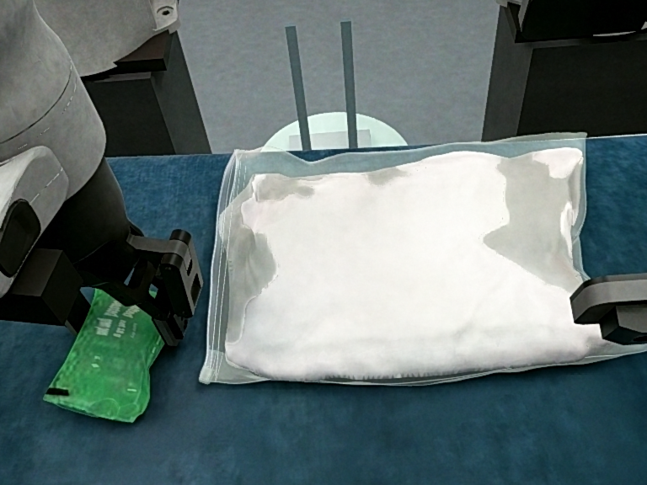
The vector from the white plastic bag @ x=241, y=258 to the point at x=411, y=198 has a length of 12.9 centimeters.
The vector from the point at x=146, y=397 to the point at x=335, y=367 has a length of 12.2 centimeters.
The vector from the point at x=173, y=301 to the point at x=417, y=185 has a length of 19.6 centimeters.
The vector from the point at x=633, y=318 to the point at x=409, y=303 has a length of 28.0 centimeters.
Along the camera's viewing axis, the white plastic bag @ x=241, y=258 is 47.3 centimeters out.
